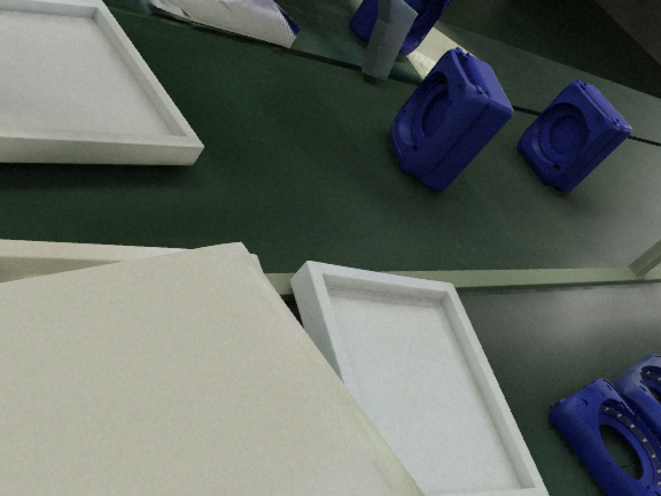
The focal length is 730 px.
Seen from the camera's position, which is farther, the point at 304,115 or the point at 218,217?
the point at 304,115

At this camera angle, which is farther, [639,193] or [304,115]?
[639,193]

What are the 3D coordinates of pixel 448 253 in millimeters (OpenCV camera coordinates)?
(212, 9, 1311)

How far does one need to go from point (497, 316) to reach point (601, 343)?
284 millimetres

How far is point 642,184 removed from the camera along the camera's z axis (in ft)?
7.46

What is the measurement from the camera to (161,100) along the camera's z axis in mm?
1035

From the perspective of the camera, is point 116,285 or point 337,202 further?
point 337,202

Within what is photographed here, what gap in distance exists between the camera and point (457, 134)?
1342 mm

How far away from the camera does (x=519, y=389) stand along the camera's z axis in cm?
114.5

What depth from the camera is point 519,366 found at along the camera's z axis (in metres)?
1.19

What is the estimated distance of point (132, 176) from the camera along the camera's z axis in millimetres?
978

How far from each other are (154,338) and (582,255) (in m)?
1.30

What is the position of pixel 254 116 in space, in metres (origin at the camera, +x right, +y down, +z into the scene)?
(-0.132, -0.228, 1.257)

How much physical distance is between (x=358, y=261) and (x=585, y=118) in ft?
2.81

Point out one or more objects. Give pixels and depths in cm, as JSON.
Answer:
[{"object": "blue housing", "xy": [588, 443], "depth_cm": 108.8}, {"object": "grey flat bar", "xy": [387, 41], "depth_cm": 158.9}]

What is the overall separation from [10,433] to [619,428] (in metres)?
1.03

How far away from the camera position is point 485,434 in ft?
3.19

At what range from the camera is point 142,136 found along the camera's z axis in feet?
3.12
